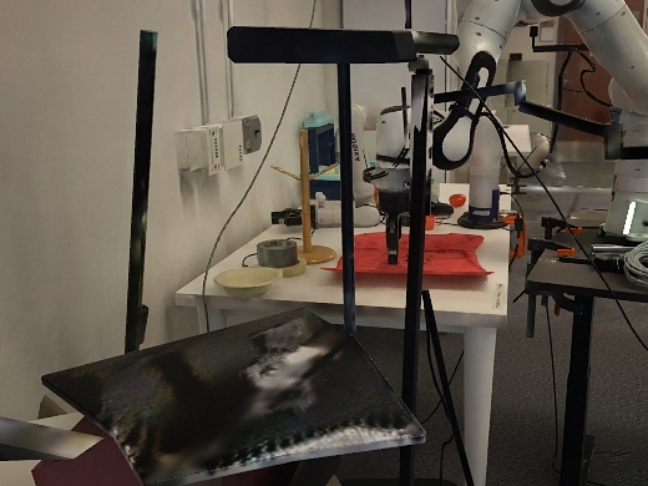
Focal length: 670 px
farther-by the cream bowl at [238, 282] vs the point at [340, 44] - 0.8 m
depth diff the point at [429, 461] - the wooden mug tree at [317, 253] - 0.3 m
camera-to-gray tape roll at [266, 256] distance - 1.7 m
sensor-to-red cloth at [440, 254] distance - 1.8 m
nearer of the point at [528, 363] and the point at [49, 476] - the point at [49, 476]
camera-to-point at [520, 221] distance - 2.1 m
